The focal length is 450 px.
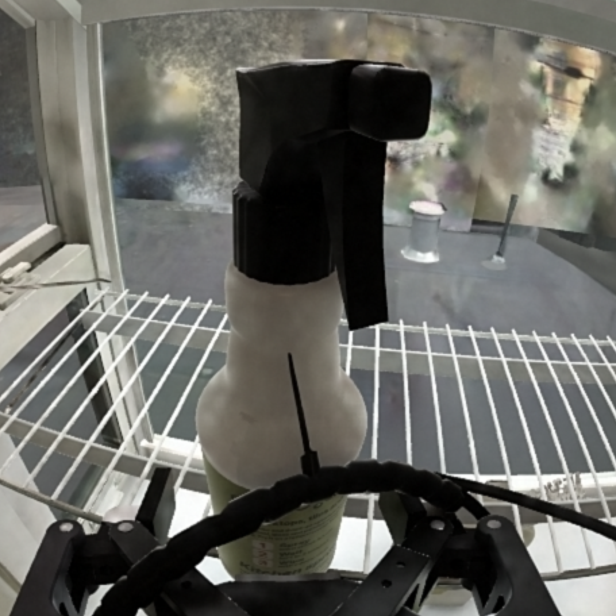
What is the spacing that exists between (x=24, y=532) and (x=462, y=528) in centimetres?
43.9

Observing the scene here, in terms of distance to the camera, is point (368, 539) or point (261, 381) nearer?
point (261, 381)

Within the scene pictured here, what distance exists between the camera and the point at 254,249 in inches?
4.62

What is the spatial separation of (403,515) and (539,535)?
1.947 feet

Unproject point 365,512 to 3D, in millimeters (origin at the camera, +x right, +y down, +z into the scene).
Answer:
(41, 140, 283)

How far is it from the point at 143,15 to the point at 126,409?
51.6 centimetres

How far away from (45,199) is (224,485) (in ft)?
1.404

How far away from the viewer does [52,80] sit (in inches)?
14.30

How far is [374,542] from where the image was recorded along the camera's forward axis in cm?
56.7

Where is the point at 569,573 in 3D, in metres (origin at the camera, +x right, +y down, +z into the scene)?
(0.167, 0.170, 0.215)

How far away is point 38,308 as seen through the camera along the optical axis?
381mm

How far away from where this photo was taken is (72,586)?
111 mm

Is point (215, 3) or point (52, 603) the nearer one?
point (52, 603)

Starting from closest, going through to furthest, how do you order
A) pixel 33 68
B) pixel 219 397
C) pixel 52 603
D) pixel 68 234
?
pixel 52 603
pixel 219 397
pixel 33 68
pixel 68 234

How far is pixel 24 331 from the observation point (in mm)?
363

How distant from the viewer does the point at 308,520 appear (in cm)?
16.3

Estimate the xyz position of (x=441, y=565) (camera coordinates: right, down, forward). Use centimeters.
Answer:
(4.5, 8.5, 12.7)

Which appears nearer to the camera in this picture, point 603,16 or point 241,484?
point 241,484

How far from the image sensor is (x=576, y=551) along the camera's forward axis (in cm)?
52.5

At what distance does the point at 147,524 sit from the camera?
0.428 feet

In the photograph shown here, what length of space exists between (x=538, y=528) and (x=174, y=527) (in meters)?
0.539

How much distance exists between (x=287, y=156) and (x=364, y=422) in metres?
0.105

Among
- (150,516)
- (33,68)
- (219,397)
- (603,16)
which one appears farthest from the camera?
(33,68)
